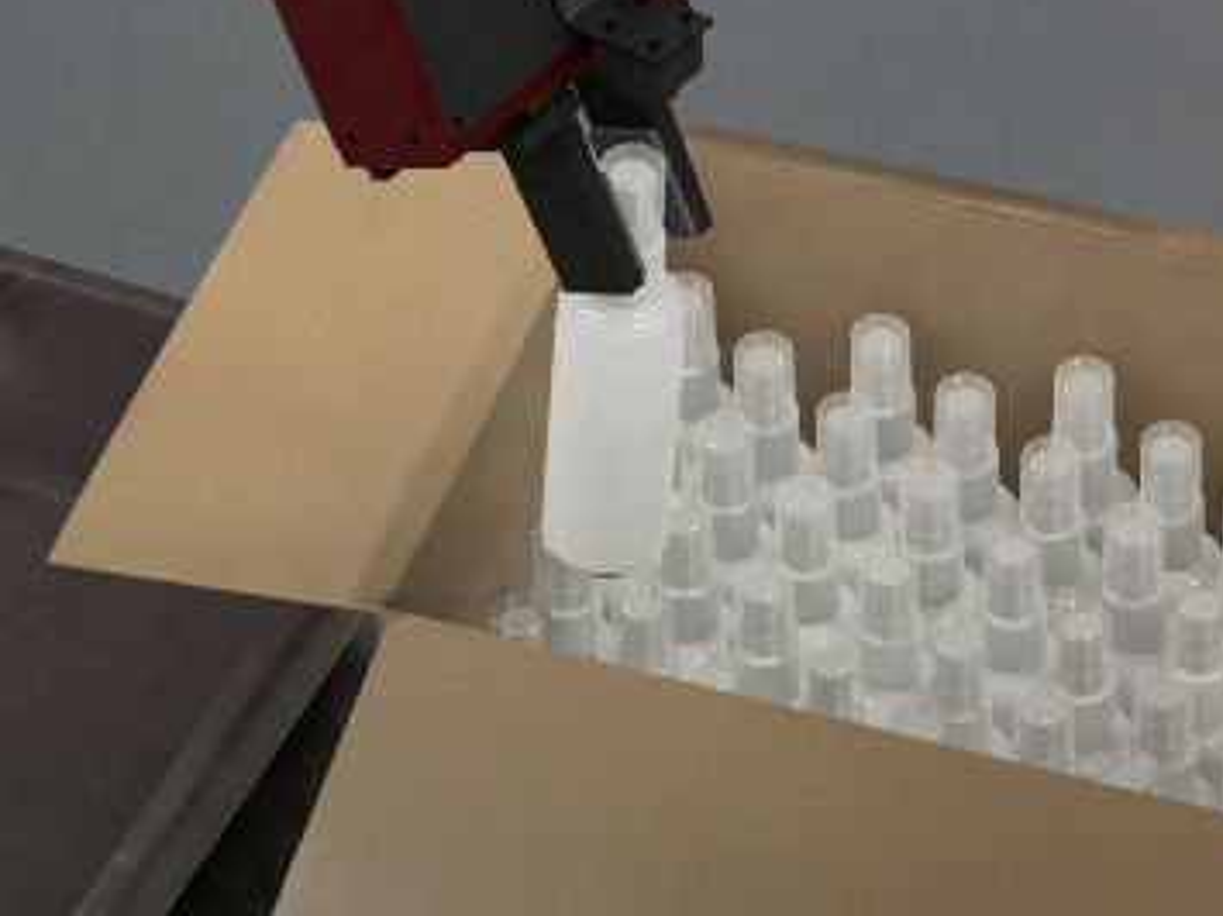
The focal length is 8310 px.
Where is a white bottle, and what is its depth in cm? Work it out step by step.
Position in the image: (611, 480)
Opposite edges: (551, 395), (678, 404)
Apparent size = √((678 − 551)² + (404 − 395)²) = 127 px
Physical size ≈ 3.8 cm
Distance = focal length × physical size ÷ apparent size = 8310 × 3.8 ÷ 127 = 248.6 cm
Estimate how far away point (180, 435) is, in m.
2.667
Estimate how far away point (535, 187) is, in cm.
247.2
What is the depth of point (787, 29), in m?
4.422
